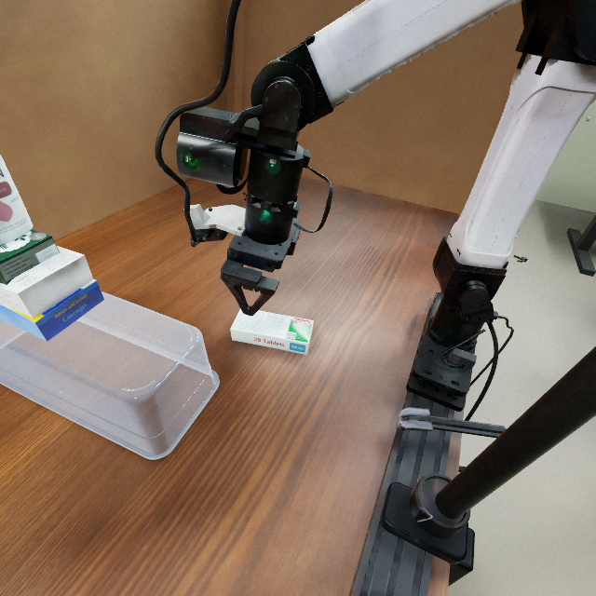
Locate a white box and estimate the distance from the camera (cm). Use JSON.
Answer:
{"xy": [279, 337], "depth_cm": 50.8}

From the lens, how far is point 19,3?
0.52 m

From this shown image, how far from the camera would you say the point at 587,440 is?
126.3 centimetres

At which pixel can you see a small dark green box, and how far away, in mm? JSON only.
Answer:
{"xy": [30, 250], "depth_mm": 358}

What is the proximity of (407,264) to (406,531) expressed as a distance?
512mm

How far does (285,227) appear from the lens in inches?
15.88

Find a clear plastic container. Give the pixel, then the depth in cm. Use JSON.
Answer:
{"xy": [106, 382], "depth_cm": 34.6}

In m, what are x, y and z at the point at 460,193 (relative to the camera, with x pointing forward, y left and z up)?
(0.910, -0.429, 0.276)

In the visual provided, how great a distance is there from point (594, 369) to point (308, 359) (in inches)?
14.19

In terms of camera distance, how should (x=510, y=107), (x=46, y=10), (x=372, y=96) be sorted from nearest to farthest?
(x=510, y=107) < (x=46, y=10) < (x=372, y=96)

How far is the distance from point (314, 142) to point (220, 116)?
0.73 meters

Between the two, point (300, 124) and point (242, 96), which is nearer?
point (300, 124)

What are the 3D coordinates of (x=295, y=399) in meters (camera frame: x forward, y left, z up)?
(0.460, 0.003, -0.135)

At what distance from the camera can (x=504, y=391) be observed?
4.621 ft

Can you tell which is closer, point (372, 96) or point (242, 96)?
point (372, 96)

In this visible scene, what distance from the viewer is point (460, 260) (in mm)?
395

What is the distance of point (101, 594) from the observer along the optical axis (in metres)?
0.30

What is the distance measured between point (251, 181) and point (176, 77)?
2.161 ft

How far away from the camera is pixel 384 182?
3.210 feet

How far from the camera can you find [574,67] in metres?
0.27
